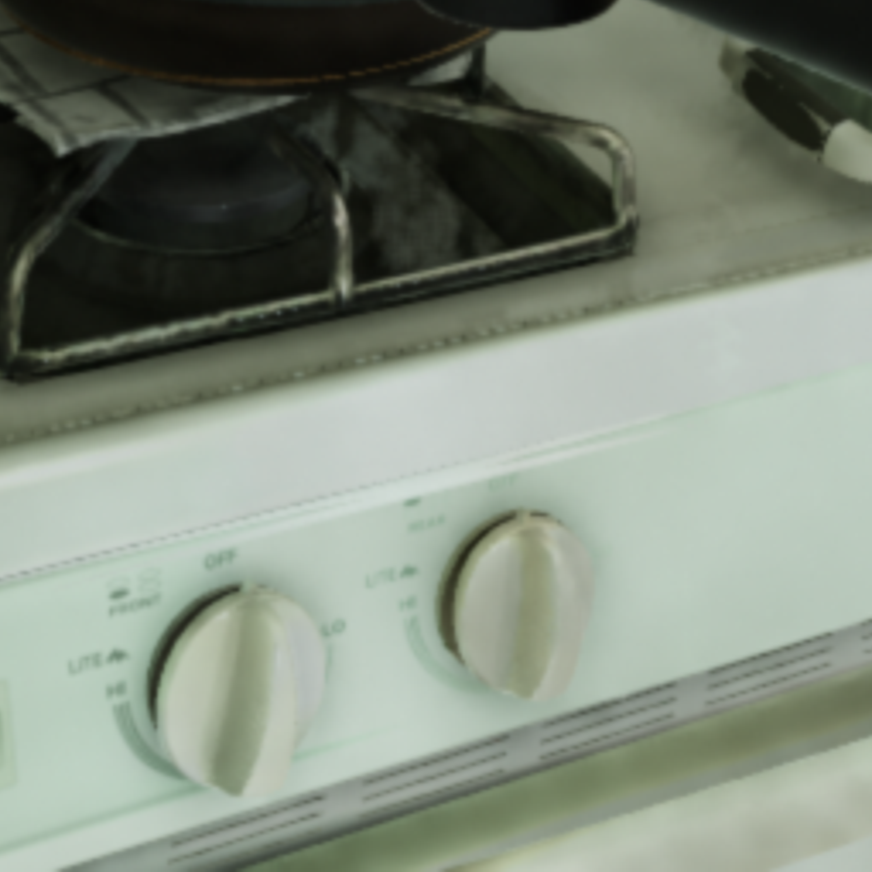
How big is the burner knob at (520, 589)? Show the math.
True span ≈ 5.4 cm
Opposite edges: (484, 683), (550, 516)
Span in pixels = √((550 - 484)² + (683 - 516)²) = 180 px
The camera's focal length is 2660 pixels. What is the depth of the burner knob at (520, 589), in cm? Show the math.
Distance from the camera = focal length × true span / span in pixels = 2660 × 5.4 / 180 = 79.8 cm
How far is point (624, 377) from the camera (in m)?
0.791
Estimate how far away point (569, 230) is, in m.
0.871
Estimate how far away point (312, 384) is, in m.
0.738
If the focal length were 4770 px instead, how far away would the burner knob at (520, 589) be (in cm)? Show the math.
Distance from the camera = focal length × true span / span in pixels = 4770 × 5.4 / 180 = 143.1 cm
